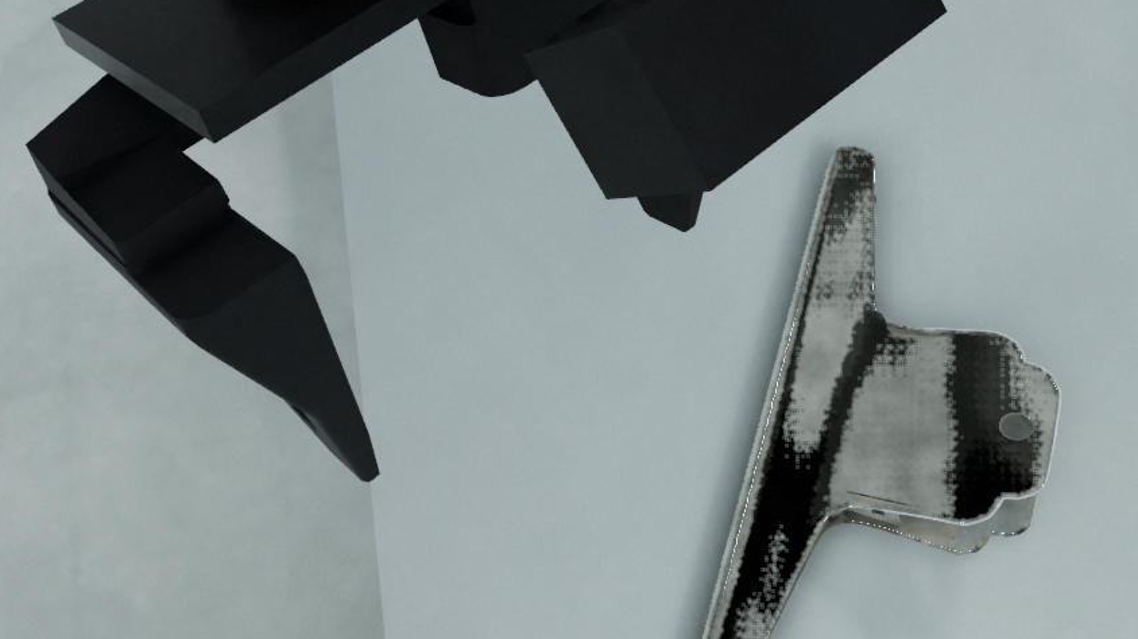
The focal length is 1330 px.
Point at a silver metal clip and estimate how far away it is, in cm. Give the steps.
Position in the image: (951, 452)
Edges: (761, 414), (1041, 488)
Span in pixels = √((1041 − 761)² + (488 − 414)²) = 290 px
Actual span ≈ 8.0 cm
Distance = focal length × actual span / span in pixels = 1330 × 8.0 / 290 = 36.7 cm
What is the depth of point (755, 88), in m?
0.154
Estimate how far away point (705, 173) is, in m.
0.151
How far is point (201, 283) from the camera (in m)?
0.208
